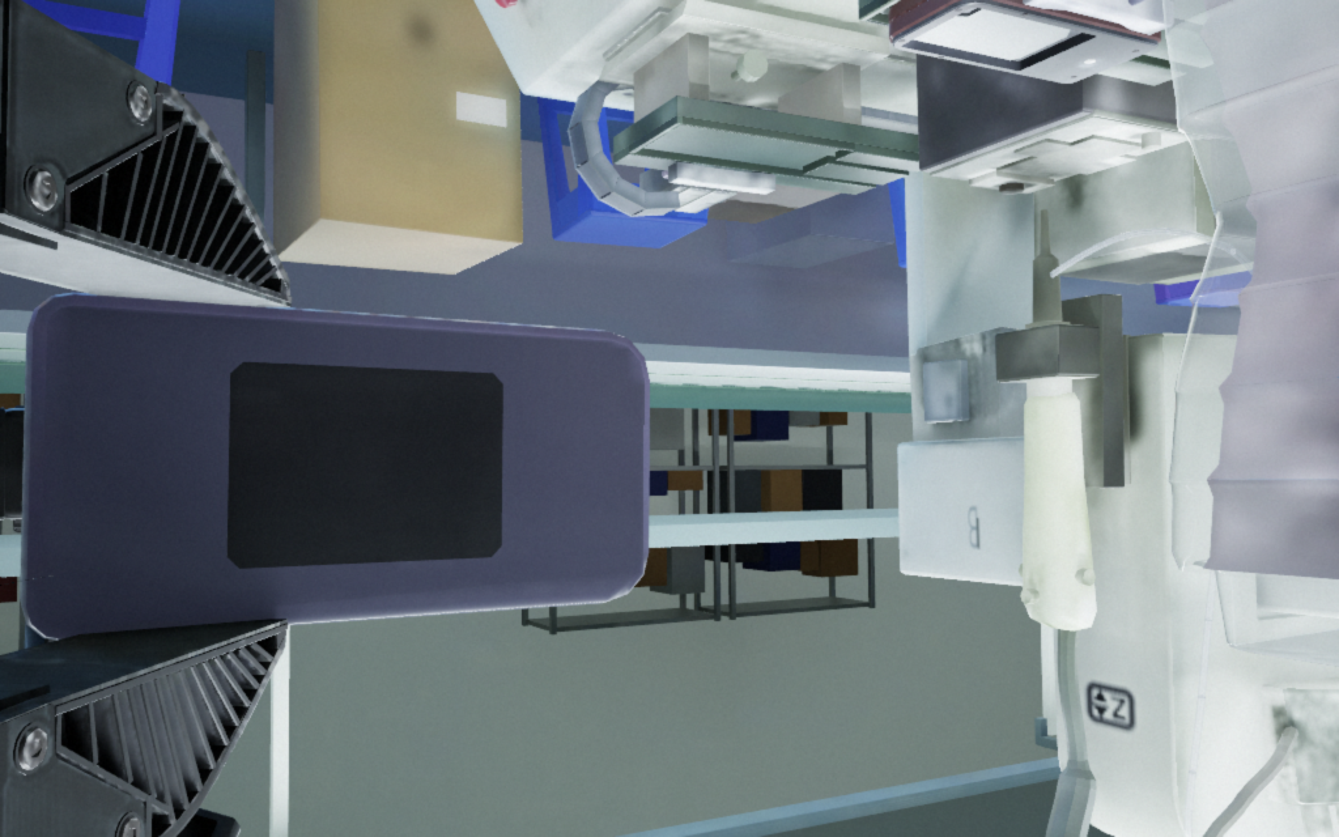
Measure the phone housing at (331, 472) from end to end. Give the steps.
Real size ≈ 10.8 cm
Opposite edges: (23, 465), (649, 480)
Size in the image = √((649 − 23)² + (480 − 465)²) = 626 px
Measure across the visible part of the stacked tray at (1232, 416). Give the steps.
Real size ≈ 1.9 cm
Opposite edges: (1254, 383), (1254, 482)
Size in the image = 482 − 383 = 99 px
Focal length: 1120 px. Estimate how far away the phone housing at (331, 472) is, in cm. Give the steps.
Distance = focal length × real size / size in the image = 1120 × 10.8 / 626 = 19.3 cm
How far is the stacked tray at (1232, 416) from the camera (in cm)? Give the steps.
Distance = focal length × real size / size in the image = 1120 × 1.9 / 99 = 21.5 cm
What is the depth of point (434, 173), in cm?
197.8
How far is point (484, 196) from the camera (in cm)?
202.3
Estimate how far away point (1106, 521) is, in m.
0.62
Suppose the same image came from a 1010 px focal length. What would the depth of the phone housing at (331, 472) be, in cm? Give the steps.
Distance = focal length × real size / size in the image = 1010 × 10.8 / 626 = 17.4 cm
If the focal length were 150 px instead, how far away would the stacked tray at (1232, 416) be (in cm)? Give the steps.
Distance = focal length × real size / size in the image = 150 × 1.9 / 99 = 2.9 cm
